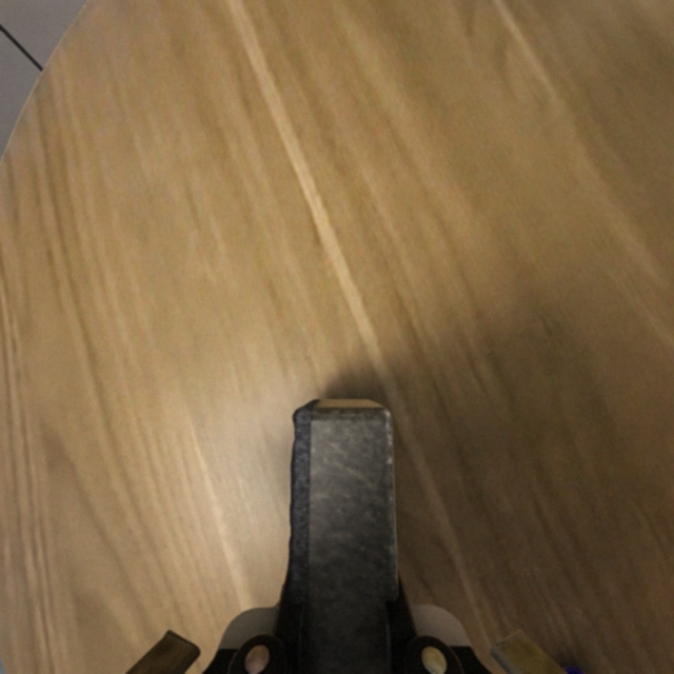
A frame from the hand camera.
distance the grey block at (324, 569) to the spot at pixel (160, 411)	12 cm.
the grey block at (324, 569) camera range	7 cm.
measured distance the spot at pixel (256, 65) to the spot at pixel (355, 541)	27 cm.
